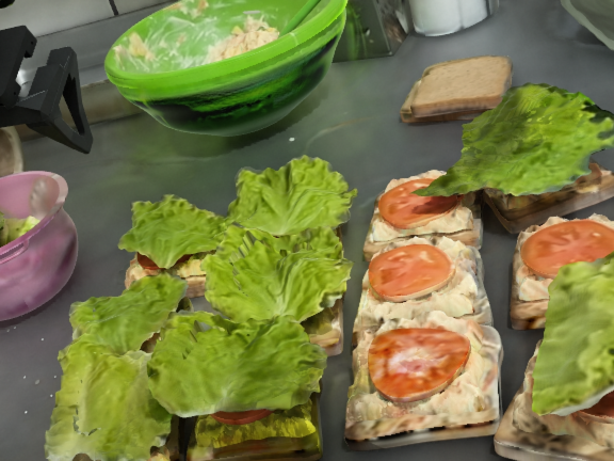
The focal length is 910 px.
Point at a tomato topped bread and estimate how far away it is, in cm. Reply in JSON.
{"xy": [450, 412], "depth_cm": 53.4}
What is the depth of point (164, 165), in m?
0.984
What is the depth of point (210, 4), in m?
1.085
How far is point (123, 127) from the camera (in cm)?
111.7
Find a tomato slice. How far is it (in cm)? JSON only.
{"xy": [392, 355], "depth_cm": 57.0}
